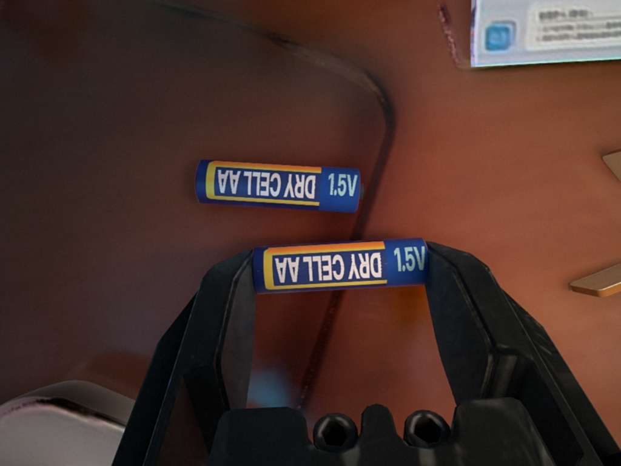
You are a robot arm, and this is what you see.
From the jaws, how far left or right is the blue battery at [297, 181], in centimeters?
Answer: left: 1.2 cm
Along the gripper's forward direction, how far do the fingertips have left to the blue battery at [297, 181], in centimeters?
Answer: about 0.8 cm
